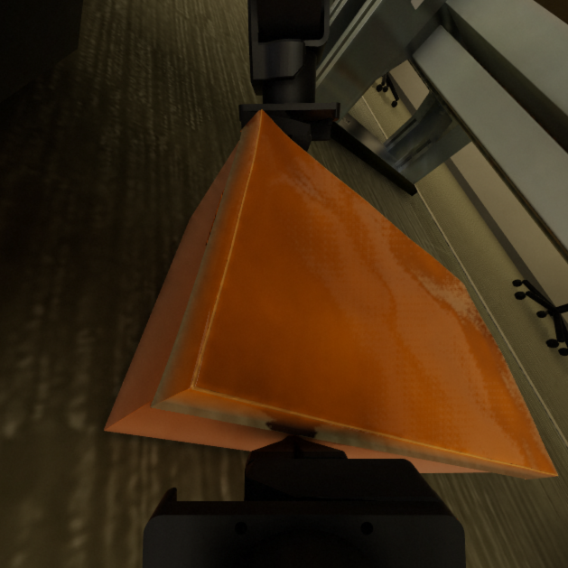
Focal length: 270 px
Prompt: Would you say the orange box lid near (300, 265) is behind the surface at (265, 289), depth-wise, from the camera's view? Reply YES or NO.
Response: YES

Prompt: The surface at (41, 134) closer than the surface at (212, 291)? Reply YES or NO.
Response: NO

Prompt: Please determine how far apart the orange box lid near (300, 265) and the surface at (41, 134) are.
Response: Around 318 millimeters, point to point.

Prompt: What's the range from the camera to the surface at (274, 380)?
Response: Looks like 116 millimeters.

